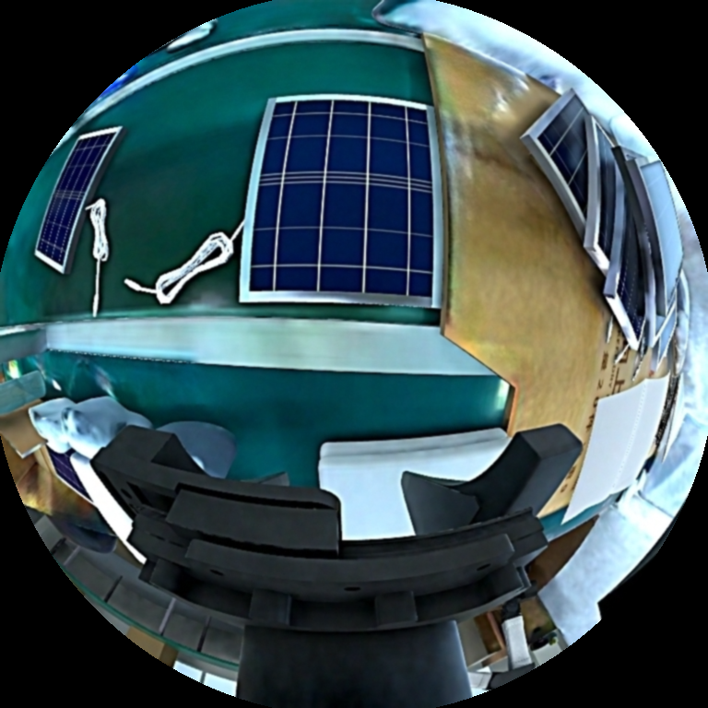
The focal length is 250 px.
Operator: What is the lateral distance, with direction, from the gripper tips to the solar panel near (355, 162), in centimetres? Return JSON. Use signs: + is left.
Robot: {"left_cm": -1.1}
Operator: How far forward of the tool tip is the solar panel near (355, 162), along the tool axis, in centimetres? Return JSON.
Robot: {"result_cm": 11.5}
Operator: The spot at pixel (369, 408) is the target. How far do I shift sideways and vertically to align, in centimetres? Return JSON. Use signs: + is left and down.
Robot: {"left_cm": -2.2, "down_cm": -0.4}
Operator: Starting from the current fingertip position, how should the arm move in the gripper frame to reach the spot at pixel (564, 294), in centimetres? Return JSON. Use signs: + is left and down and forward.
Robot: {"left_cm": -23.1, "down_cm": -11.4, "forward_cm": 8.7}
